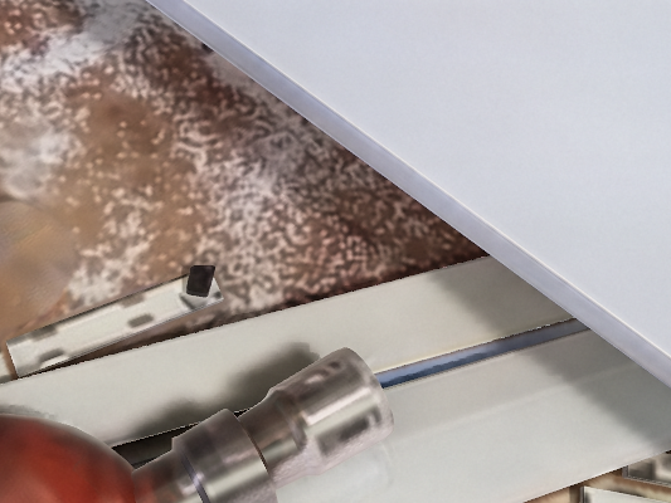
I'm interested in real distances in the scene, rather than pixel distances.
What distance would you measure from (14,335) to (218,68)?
0.506 ft

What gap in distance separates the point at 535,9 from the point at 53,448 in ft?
0.788

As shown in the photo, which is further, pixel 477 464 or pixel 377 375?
pixel 377 375

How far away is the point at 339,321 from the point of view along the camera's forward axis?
32.6 centimetres

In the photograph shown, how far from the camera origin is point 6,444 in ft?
0.786

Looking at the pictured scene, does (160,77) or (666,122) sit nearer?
(666,122)

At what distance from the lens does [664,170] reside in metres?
0.300

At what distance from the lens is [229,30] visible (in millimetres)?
289

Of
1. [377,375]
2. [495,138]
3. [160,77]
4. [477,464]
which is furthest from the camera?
[160,77]

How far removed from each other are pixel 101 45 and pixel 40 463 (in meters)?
0.209

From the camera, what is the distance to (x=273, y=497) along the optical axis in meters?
0.264

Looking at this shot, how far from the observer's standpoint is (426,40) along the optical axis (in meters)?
0.304

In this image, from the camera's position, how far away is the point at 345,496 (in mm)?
302

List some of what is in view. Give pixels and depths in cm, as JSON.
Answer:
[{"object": "short slotted strip", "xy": [112, 326], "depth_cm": 32.0}, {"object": "small black block", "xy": [198, 288], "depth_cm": 32.6}]

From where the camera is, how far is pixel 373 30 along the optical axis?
30.1cm

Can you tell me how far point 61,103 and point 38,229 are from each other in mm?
62

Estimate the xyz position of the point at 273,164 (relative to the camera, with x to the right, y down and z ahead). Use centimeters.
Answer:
(-2.8, -4.0, 36.6)

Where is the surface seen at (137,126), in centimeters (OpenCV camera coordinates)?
(-8.9, -5.6, 36.1)
